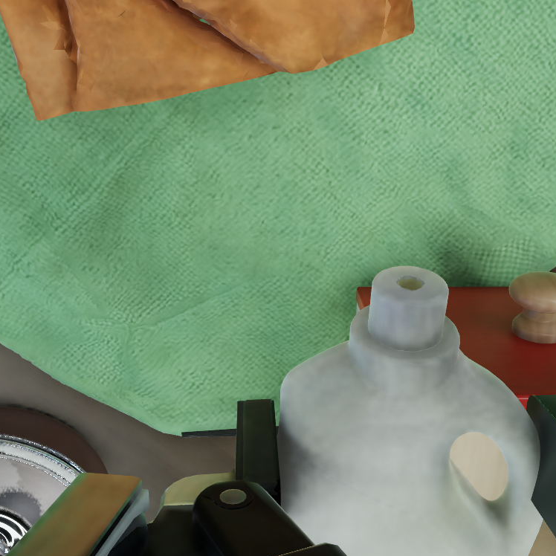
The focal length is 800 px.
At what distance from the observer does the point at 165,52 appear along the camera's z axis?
20.3cm

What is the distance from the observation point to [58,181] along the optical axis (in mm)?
291

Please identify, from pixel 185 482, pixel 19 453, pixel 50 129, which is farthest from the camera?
pixel 19 453

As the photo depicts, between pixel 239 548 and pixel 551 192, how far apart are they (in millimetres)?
236

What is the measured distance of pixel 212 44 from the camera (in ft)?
0.680

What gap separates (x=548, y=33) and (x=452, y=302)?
0.100m

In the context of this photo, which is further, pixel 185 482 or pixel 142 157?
pixel 142 157

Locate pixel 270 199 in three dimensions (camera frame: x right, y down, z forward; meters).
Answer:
(-0.003, -0.029, 0.299)

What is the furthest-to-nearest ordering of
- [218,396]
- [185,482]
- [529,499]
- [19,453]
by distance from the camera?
[218,396]
[19,453]
[529,499]
[185,482]

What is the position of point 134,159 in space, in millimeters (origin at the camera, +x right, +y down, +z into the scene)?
(-51, -42, 288)

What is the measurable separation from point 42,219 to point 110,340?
5.5cm

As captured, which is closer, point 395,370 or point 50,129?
point 395,370

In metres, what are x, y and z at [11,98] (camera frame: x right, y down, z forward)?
(-0.091, -0.061, 0.278)

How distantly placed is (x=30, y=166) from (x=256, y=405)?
170 millimetres

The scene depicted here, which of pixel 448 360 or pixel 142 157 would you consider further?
pixel 142 157

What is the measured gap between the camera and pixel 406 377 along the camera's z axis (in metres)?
0.138

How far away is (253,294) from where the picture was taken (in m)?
0.312

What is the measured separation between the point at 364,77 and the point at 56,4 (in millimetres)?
114

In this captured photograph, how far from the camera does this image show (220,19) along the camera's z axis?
7.96 inches

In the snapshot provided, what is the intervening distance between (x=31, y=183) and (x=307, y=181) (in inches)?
3.94

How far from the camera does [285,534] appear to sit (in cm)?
10.8

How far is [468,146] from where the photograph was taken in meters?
0.293

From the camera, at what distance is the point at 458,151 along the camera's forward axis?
0.964 feet
